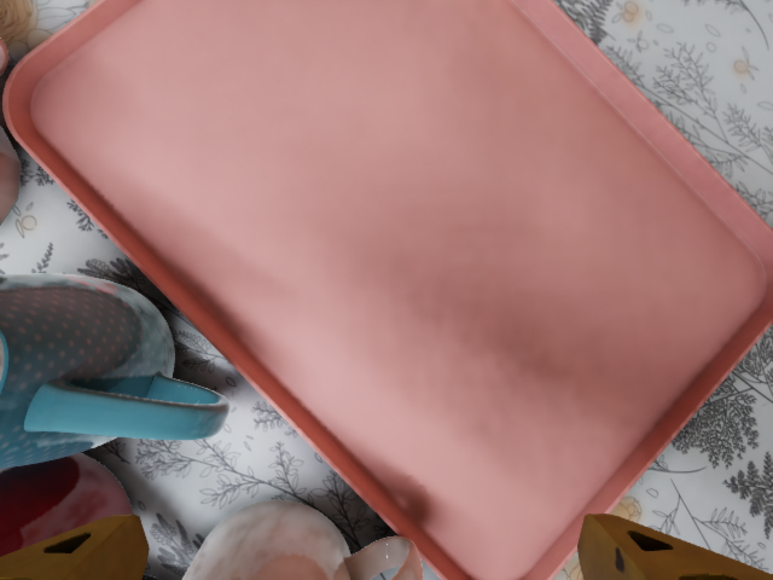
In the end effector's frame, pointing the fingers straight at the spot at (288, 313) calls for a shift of 0.048 m left and 0.028 m down.
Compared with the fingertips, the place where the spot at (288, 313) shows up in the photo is higher.
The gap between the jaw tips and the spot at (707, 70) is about 0.336 m.
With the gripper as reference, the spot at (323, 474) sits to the left.
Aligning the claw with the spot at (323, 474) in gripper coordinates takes 0.029 m left and 0.103 m down.
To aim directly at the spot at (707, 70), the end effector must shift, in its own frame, up.
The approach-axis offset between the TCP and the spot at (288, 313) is 0.150 m.
